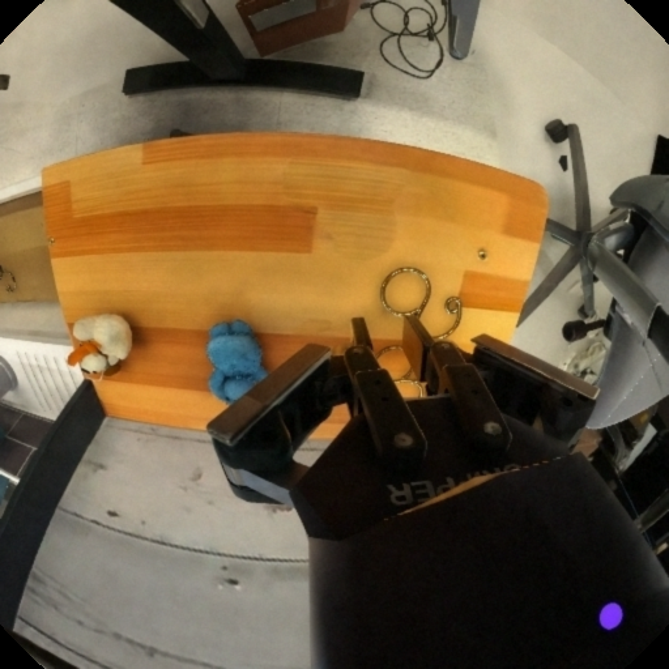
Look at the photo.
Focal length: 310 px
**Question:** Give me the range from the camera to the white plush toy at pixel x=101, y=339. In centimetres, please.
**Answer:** 18 cm

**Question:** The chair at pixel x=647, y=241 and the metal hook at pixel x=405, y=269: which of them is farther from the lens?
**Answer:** The chair

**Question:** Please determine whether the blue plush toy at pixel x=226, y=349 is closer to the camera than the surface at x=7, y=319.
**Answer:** Yes

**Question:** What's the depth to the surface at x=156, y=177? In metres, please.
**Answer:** 0.16 m

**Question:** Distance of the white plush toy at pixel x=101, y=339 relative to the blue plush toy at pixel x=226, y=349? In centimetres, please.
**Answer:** 10 cm

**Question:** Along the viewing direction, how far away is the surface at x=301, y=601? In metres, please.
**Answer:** 0.15 m

